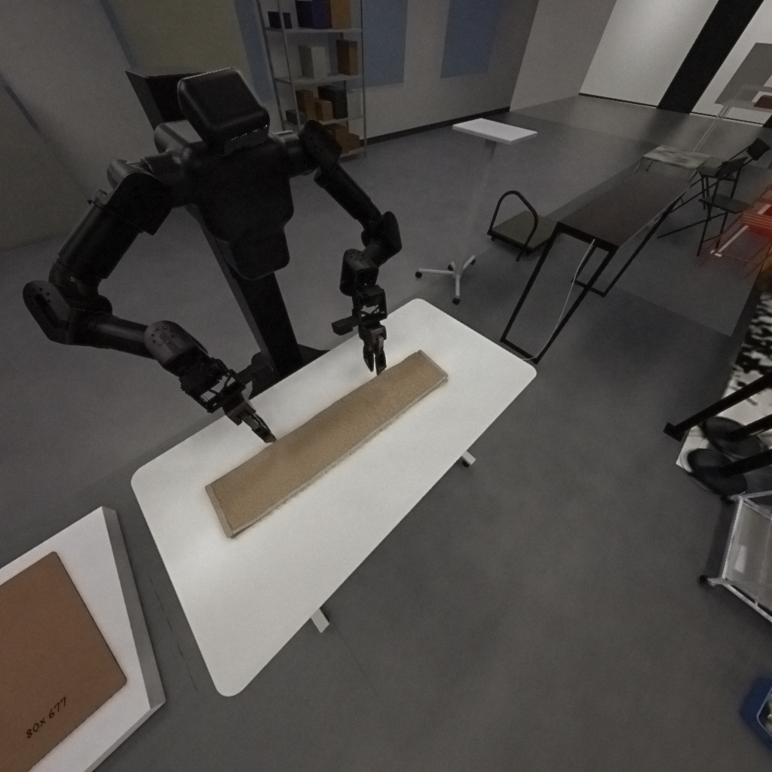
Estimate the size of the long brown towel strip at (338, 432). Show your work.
Real span ≈ 79.1 cm
Endpoints: (216, 514), (438, 366)
Span in the image = √((438 − 216)² + (514 − 366)²) = 267 px
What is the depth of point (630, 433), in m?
1.797
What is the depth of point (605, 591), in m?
1.303
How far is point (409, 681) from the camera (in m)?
1.112
